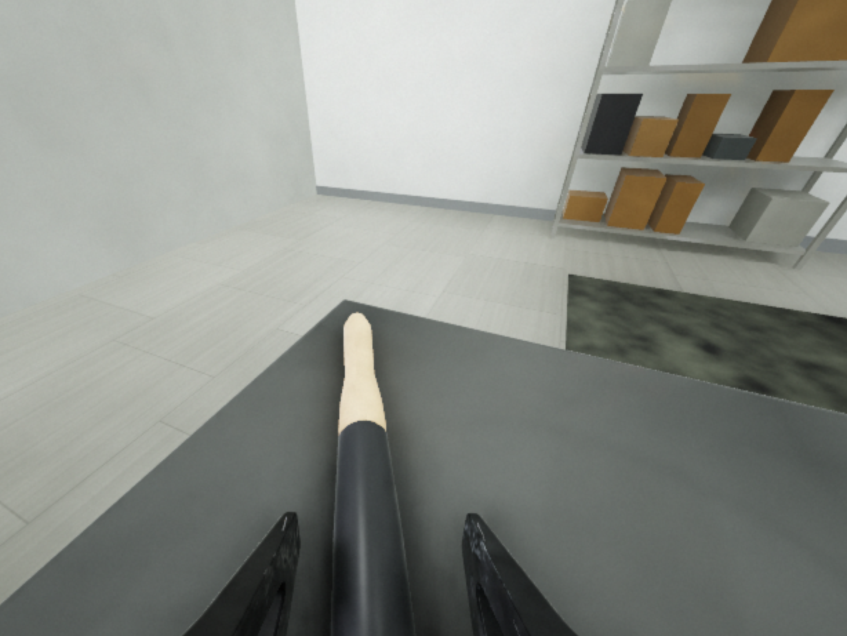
What planar move lines the claw up with the spot at pixel (x=668, y=533), no forward motion? Answer in millimetres. Use a full sentence. -> Getting the TCP in line with the spot at pixel (x=668, y=533) takes 94 millimetres to the right and 19 millimetres down.
from the fingertips, is the spot at pixel (x=778, y=500) under 70 millimetres away -> no
Given the gripper's current pointing direction, how far ahead of the fingertips is the spot at pixel (x=773, y=523)? Answer in millimetres. Use a full sentence. -> The spot at pixel (x=773, y=523) lies ahead of the gripper tips, along the gripper axis, by 14 millimetres.
Measured only along the gripper's pointing direction, how far away from the fingertips is the spot at pixel (x=668, y=533)? Answer in millimetres. Use a full sentence. -> Along the tool axis, the spot at pixel (x=668, y=533) sits beyond the tool tip by 11 millimetres.
How far do the fingertips need to slide left or right to match up with the spot at pixel (x=773, y=523)? Answer in millimetres. Use a full sentence. -> The sideways correction needed to align the end effector with the spot at pixel (x=773, y=523) is 131 millimetres to the right.
